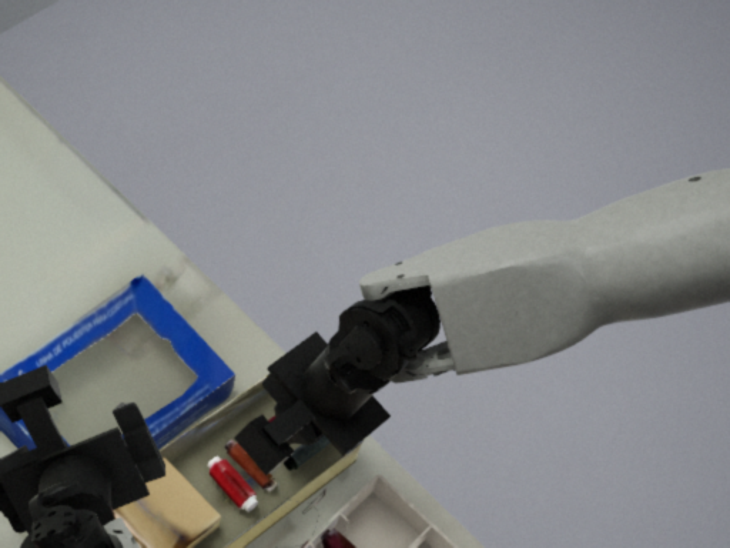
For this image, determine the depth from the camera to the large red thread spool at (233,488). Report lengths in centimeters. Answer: 132.9 cm
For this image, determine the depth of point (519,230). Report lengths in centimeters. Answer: 117.7 cm
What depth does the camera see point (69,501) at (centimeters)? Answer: 109.4 cm
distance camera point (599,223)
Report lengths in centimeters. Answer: 114.5 cm
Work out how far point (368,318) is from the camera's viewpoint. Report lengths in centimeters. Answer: 115.3 cm
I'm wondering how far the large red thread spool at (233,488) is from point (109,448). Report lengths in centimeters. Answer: 20.0 cm
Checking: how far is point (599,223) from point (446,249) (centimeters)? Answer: 12.7 cm
